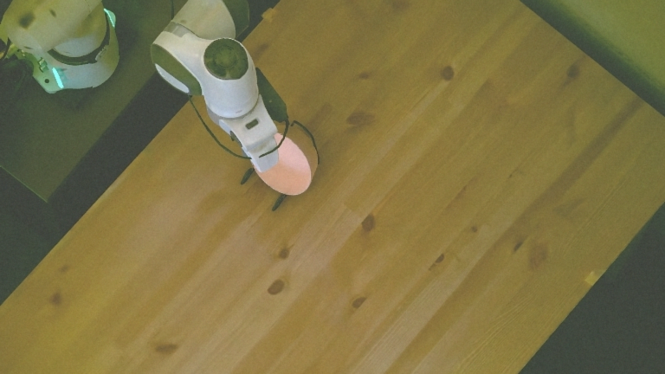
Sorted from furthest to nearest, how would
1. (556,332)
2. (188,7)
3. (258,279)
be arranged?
(556,332), (258,279), (188,7)

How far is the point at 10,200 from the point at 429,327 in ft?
3.584

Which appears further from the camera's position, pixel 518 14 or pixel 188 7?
pixel 518 14

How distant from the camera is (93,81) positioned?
4709 millimetres

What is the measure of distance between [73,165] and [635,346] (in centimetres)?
124.0

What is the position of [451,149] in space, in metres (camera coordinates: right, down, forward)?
(0.207, -0.065, 4.551)

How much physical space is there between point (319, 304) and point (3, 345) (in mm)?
541

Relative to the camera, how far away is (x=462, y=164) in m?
4.544

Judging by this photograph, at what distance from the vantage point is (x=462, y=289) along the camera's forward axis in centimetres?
448.4

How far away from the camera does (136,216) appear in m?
4.509

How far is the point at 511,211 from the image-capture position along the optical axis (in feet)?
14.838

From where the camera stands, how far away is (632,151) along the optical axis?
4555 millimetres

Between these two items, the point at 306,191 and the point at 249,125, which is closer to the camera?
the point at 249,125

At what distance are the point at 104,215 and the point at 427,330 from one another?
58.9 cm

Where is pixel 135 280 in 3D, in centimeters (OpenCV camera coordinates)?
(-33.6, 16.0, 447.8)

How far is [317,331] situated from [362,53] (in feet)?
1.656

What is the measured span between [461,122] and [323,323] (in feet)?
1.418

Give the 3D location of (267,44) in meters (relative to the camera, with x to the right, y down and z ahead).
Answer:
(-0.115, -0.250, 4.598)

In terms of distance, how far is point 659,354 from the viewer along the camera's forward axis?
5215 mm

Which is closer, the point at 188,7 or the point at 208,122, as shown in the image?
the point at 188,7

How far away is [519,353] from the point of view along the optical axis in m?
4.455

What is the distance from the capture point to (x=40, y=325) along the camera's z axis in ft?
14.615

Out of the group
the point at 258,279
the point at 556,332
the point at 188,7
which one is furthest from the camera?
the point at 556,332
